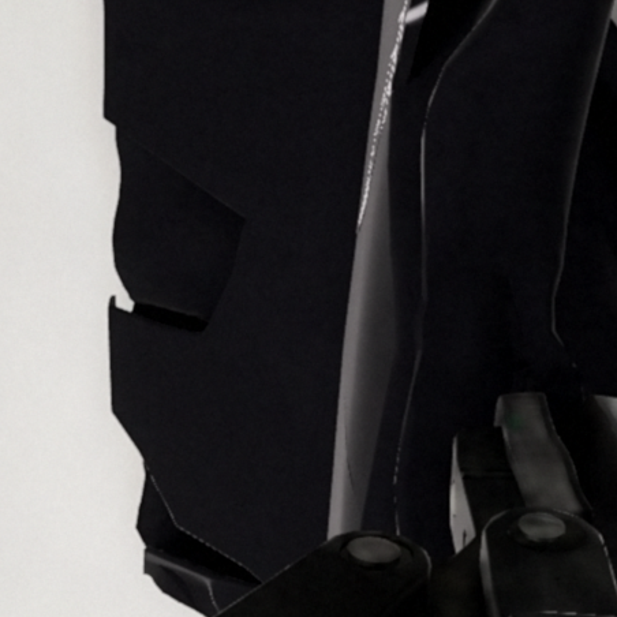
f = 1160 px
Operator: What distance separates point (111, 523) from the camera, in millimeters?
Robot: 405 mm.
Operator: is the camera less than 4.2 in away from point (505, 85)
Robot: No.
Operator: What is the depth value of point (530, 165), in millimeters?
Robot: 159 mm.
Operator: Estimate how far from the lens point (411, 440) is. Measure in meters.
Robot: 0.167 m.
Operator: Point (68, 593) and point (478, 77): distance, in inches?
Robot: 12.9 in.
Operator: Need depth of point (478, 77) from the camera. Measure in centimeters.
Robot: 15.3 cm.
